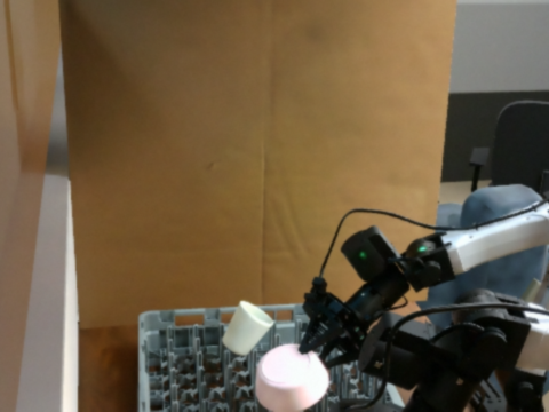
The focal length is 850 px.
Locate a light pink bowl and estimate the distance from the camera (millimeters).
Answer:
(285,380), 1317 millimeters

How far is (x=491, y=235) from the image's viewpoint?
135.5 cm

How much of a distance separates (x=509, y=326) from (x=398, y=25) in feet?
3.375

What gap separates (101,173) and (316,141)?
45.9cm

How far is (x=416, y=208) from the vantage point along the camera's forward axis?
1946 millimetres

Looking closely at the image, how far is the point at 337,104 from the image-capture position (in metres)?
1.811

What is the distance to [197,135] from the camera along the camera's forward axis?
1.772 metres

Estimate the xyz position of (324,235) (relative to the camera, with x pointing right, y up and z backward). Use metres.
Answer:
(0.112, -0.066, -1.926)

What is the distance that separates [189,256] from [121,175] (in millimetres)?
242

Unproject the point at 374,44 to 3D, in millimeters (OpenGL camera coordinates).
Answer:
(208, 337, -1777)

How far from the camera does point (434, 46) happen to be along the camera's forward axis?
71.17 inches

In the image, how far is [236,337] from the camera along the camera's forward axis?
1.619 m

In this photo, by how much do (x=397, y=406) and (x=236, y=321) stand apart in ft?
2.146

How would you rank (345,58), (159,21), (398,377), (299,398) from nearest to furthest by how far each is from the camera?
(398,377) → (299,398) → (159,21) → (345,58)

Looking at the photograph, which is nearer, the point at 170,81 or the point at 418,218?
the point at 170,81

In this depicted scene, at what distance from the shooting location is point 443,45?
1.811m

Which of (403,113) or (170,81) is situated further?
(403,113)

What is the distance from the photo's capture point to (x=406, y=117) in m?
1.856
